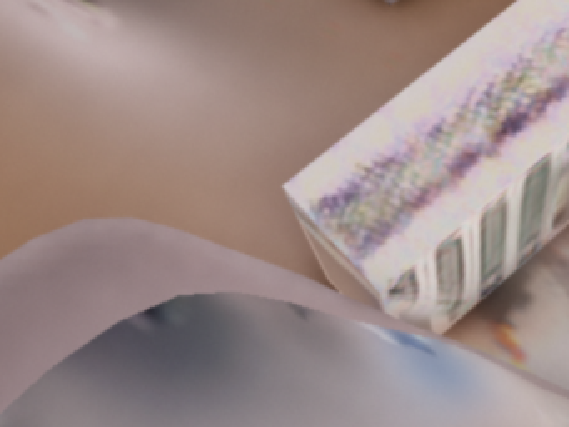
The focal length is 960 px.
Based on this photo, what's the distance between the spot at (x=267, y=34) and the spot at (x=75, y=409), in centimeters? Answer in JSON. Answer: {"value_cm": 26.0}
Based on this photo, what's the distance between the spot at (x=186, y=229) and the spot at (x=24, y=94), in centimeters? Answer in JSON. Answer: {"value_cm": 10.5}
Based on this photo, what's the distance between the spot at (x=222, y=316) and the spot at (x=312, y=309), in centimeters? Answer in JSON. Answer: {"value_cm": 2.9}
How far does the camera sit from the spot at (x=222, y=316), in centimeters? Answer in JSON. Answer: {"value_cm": 22.4}
Can you see whether the spot at (x=14, y=227) or the spot at (x=312, y=309) is farther from the camera? Answer in JSON. Answer: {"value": "spot at (x=14, y=227)"}
